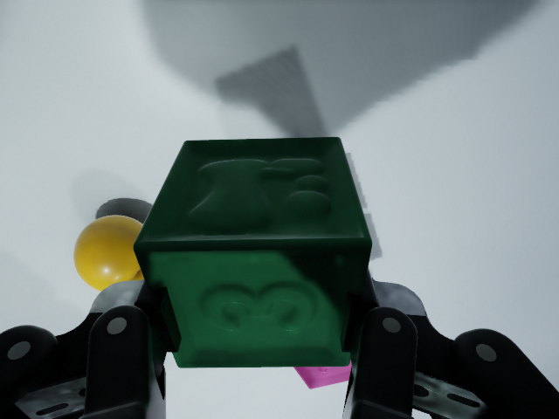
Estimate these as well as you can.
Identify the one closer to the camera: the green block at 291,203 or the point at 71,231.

green block at 291,203

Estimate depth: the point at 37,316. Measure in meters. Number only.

0.36

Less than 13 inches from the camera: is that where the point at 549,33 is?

yes

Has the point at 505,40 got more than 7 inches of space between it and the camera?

yes

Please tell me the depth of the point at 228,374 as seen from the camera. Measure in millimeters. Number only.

445

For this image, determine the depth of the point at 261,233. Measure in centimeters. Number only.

8

